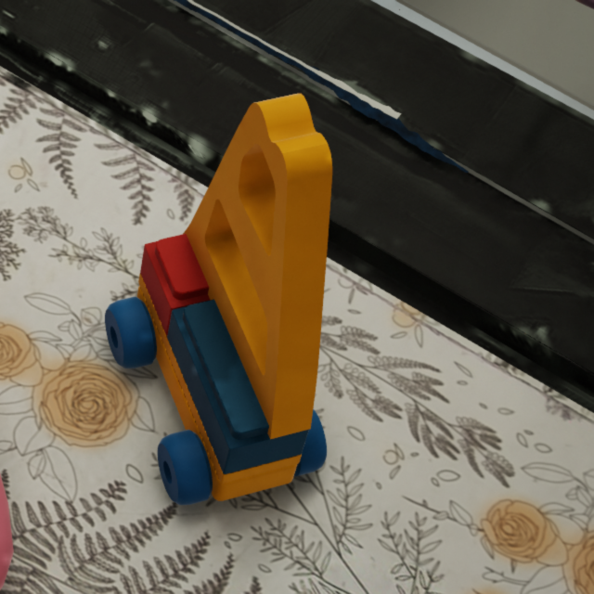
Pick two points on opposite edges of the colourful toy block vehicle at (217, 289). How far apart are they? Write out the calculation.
Physical size ≈ 13.1 cm
Opposite edges: (213, 497), (220, 162)
Size in pixels = √((220 - 213)² + (497 - 162)²) = 335 px
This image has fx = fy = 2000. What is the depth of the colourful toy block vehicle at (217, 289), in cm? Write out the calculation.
Depth = focal length · physical size / size in pixels = 2000 · 13.1 / 335 = 78.2 cm
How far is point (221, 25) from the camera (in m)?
0.902
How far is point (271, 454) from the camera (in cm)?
74.1
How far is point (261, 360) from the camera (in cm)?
72.6
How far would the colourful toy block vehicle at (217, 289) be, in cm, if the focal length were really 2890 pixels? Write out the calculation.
Depth = focal length · physical size / size in pixels = 2890 · 13.1 / 335 = 113.0 cm
